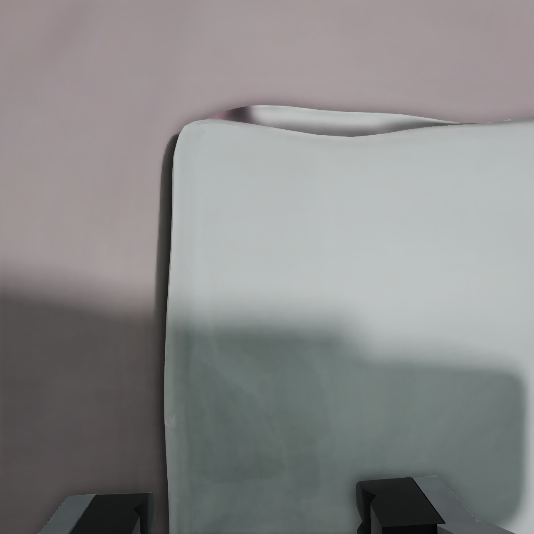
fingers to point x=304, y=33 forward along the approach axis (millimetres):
37
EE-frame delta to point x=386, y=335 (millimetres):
right: 29; up: 32; forward: 16
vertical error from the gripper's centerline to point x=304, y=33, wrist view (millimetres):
up: 108
